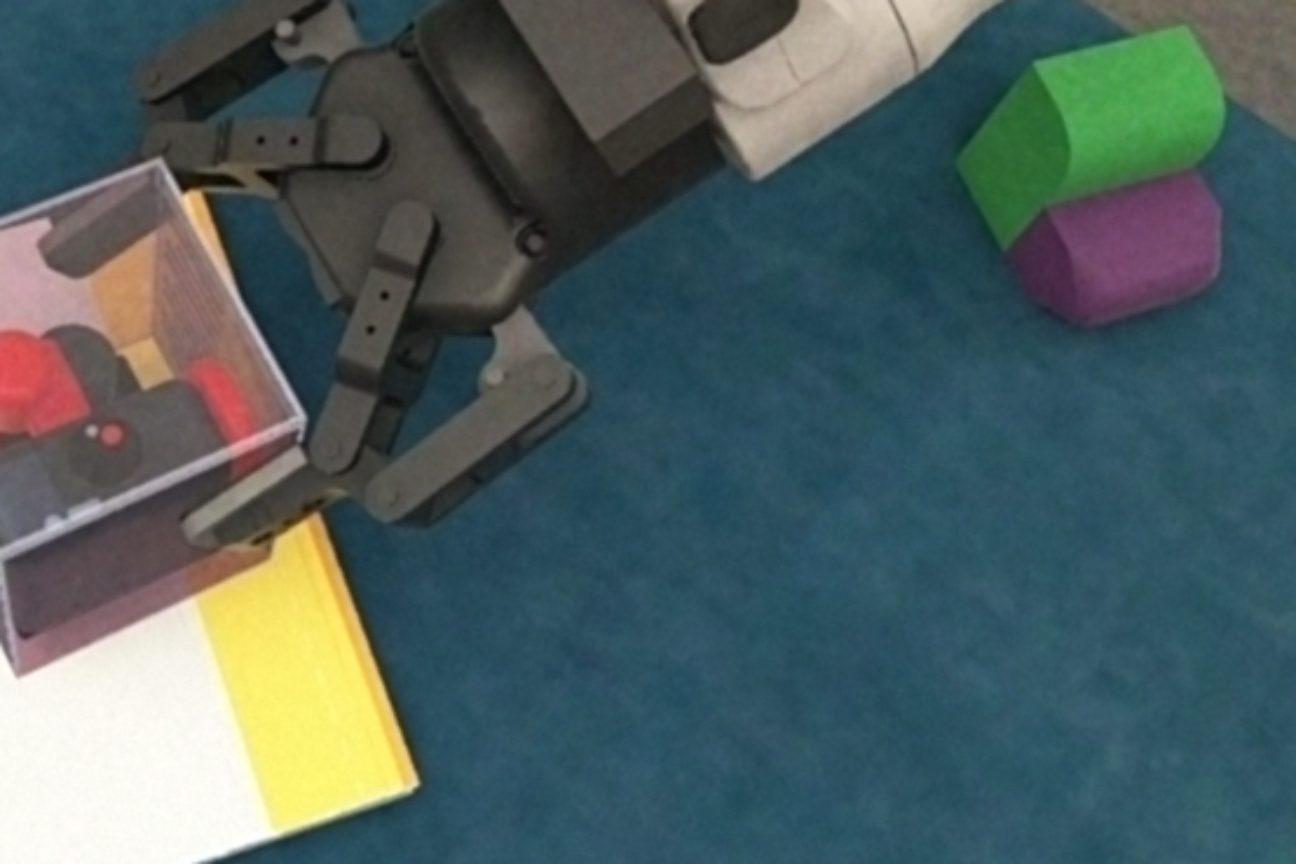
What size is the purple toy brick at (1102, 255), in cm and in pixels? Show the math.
Real span ≈ 6.9 cm
Opposite edges: (1019, 278), (1218, 225)
Apparent span = √((1218 − 1019)² + (278 − 225)²) = 206 px
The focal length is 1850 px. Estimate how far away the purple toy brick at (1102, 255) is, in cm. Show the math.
Distance = focal length × real span / apparent span = 1850 × 6.9 / 206 = 62.0 cm
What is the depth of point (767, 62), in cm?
41.0
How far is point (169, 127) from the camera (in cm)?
48.2
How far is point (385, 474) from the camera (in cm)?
44.5
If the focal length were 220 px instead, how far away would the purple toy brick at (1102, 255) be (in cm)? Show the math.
Distance = focal length × real span / apparent span = 220 × 6.9 / 206 = 7.4 cm
